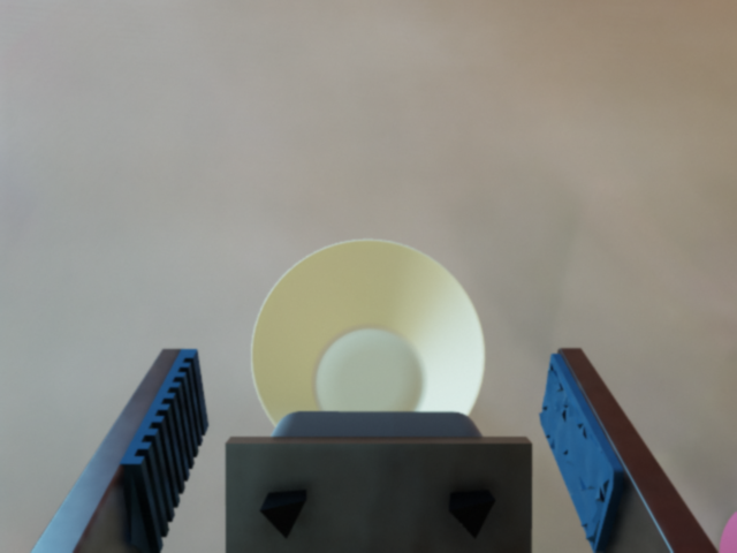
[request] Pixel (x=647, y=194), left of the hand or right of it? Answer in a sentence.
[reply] For pixel (x=647, y=194), it's right.
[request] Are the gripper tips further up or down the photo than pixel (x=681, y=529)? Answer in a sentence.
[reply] In the photo, the gripper tips appear further up.
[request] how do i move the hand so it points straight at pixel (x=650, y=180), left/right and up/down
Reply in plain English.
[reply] 5.6 inches to the right and 0.3 inches up in the gripper's frame.
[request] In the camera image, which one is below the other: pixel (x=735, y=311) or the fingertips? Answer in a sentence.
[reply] The fingertips appear below pixel (x=735, y=311) in the camera image.
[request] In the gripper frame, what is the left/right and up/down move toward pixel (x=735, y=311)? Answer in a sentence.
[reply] To center pixel (x=735, y=311) on the tool axis, the gripper moves 6.8 inches to the right and 1.7 inches down.
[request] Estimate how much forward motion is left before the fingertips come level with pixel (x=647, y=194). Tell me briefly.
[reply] 6.3 inches.
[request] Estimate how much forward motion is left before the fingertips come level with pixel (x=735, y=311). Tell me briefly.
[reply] About 4.7 inches.
